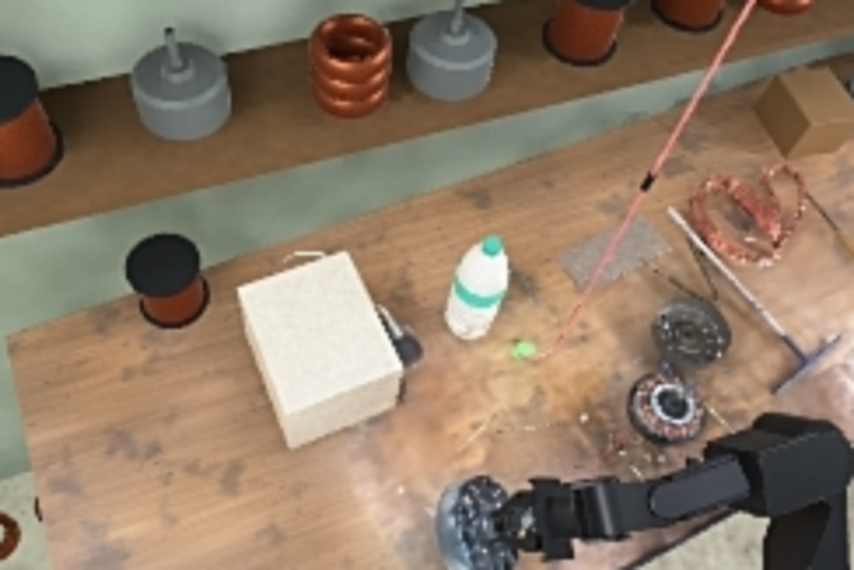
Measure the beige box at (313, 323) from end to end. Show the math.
Physical size ~ 28.0 cm
Edge pixels: (293, 269), (351, 423)
Apparent size = sqrt((351 - 293)**2 + (423 - 269)**2) = 165 px
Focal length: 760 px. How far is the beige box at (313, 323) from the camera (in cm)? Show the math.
Distance = focal length * physical size / apparent size = 760 * 28.0 / 165 = 129.0 cm
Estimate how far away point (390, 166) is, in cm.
166.6
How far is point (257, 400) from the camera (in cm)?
134.5
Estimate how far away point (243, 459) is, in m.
1.284
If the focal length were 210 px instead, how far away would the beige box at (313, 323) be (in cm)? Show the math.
Distance = focal length * physical size / apparent size = 210 * 28.0 / 165 = 35.6 cm
